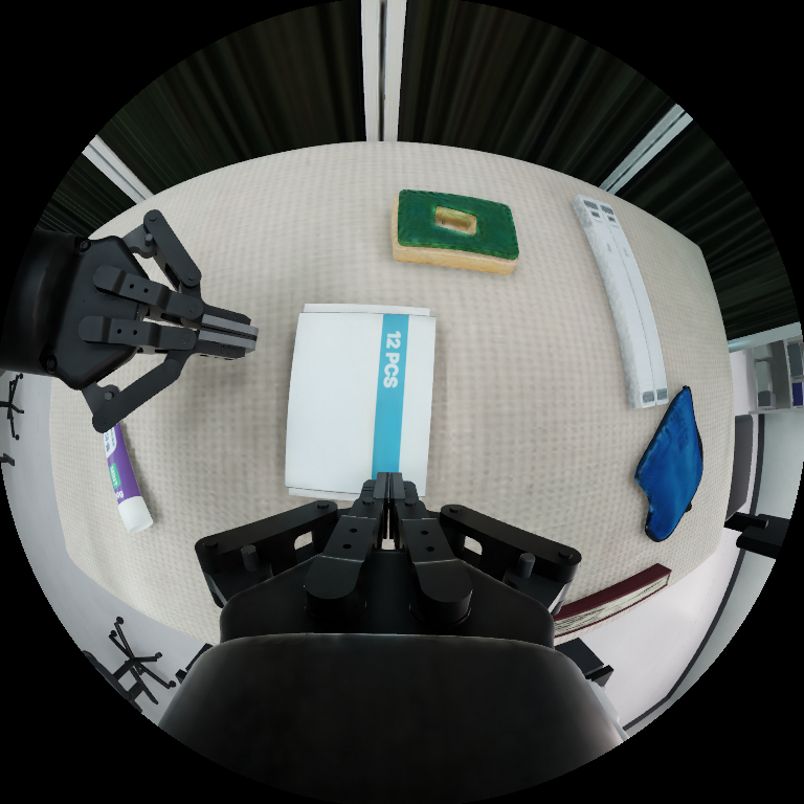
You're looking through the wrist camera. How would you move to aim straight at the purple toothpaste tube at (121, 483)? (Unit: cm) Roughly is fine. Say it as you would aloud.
Left twenty-seven centimetres, then down three centimetres.
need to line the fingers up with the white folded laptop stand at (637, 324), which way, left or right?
Right.
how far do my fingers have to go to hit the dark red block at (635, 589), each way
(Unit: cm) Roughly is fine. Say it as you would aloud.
Right twenty-eight centimetres, then down eighteen centimetres, then forward two centimetres.
